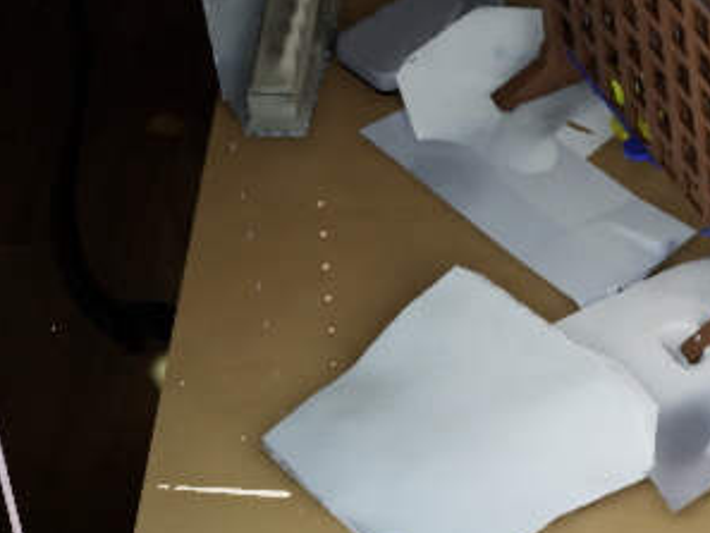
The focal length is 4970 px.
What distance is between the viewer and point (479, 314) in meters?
2.967

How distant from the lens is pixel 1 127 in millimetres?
4323

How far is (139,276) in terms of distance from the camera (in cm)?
416.5

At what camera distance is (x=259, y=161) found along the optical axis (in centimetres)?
313.8

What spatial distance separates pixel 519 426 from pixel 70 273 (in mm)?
1316

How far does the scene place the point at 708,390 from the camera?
115.38 inches

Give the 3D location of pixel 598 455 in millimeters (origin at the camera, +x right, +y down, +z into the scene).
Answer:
(142, 110, 2895)

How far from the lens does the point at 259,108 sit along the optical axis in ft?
10.313

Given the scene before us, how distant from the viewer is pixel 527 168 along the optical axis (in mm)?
3101

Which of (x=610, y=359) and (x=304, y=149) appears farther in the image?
(x=304, y=149)

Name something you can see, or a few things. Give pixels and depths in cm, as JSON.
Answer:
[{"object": "paper sheet", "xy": [515, 223], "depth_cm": 306.5}]

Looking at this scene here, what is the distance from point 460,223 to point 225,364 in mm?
179

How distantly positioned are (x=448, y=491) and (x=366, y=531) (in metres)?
0.053

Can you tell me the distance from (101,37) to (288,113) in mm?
1271

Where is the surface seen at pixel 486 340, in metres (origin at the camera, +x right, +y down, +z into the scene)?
(0.078, 0.044, 2.954)

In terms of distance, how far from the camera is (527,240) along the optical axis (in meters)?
3.052
